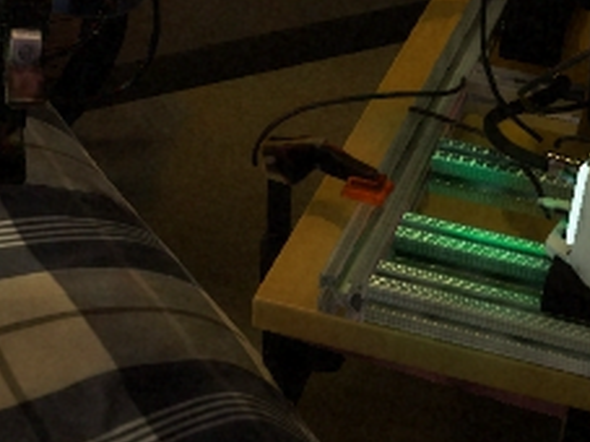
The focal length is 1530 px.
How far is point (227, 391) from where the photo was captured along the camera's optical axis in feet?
3.96

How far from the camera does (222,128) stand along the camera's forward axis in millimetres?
2803

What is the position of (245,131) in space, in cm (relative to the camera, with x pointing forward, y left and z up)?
(280.0, 9.0, 16.4)

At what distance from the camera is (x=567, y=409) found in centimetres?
120.6

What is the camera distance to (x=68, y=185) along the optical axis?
1475 millimetres

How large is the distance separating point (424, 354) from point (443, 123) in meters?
0.27

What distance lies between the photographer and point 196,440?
1147 mm

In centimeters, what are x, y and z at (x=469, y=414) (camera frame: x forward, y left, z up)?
(218.9, -24.9, -27.6)

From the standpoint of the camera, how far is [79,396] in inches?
46.53

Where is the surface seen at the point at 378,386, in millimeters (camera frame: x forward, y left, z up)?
(2231, -121, -239)

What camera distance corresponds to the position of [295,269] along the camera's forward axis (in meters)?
1.25

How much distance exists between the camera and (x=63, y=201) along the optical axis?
4.732 ft

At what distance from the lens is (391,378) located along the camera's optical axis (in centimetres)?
224.7
